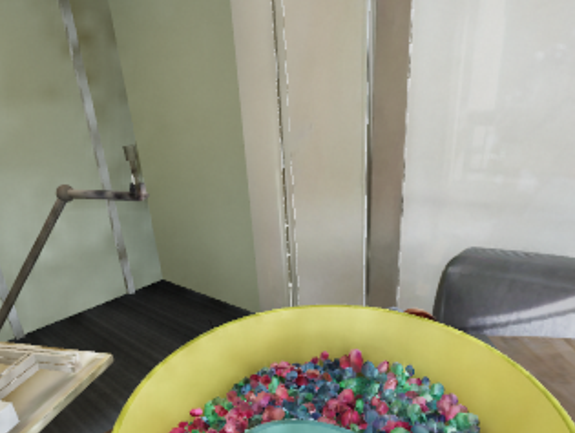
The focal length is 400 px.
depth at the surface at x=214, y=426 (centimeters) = 17.1
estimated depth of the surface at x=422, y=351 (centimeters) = 20.9
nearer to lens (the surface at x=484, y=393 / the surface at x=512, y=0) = surface at x=484, y=393
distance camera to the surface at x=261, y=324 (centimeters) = 22.9
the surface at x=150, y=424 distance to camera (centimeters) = 16.2
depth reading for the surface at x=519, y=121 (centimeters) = 143.4
